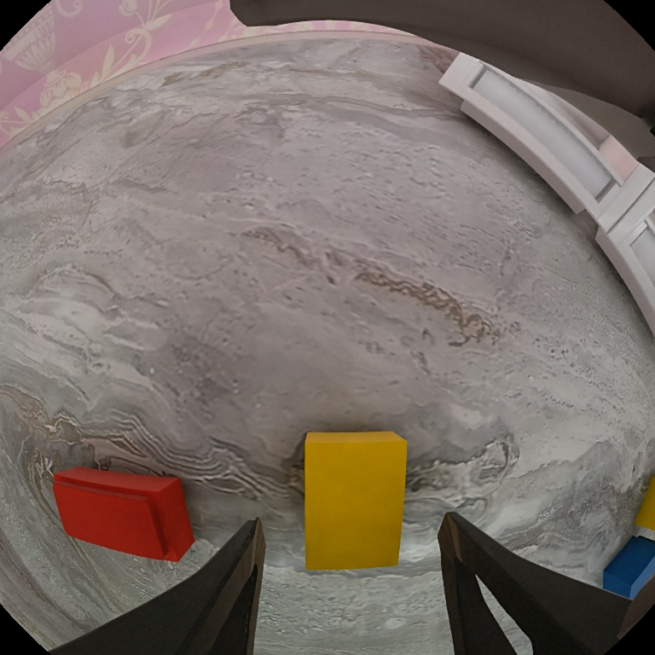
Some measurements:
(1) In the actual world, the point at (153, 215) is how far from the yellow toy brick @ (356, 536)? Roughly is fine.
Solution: 17 centimeters.
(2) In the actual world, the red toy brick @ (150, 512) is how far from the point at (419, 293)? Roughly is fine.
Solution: 14 centimeters.
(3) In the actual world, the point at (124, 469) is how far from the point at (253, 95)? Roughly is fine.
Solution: 22 centimeters.
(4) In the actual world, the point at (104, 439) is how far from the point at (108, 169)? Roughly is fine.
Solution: 16 centimeters.
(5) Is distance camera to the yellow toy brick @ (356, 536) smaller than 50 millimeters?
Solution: No.
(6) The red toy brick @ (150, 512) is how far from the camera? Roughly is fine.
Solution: 8 centimeters.
